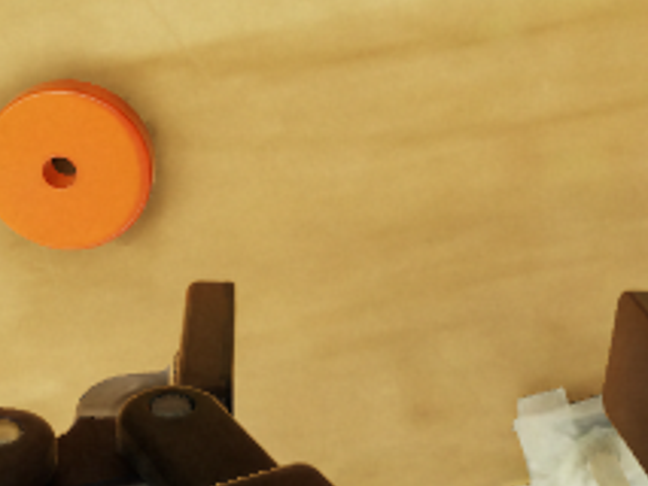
Order the point at (153, 232) and the point at (241, 463) by distance to the camera: which is closest?
The point at (241, 463)
Tell me the distance between the camera and the point at (603, 189).
24.9 cm
Depth comparison between the point at (168, 414) and the point at (120, 253): which is farther?
The point at (120, 253)
What's the depth to the orange disc at pixel (34, 113)?
22.5 cm
distance camera the point at (494, 469)
27.5 cm
Depth to the point at (342, 293), please.
25.5 cm
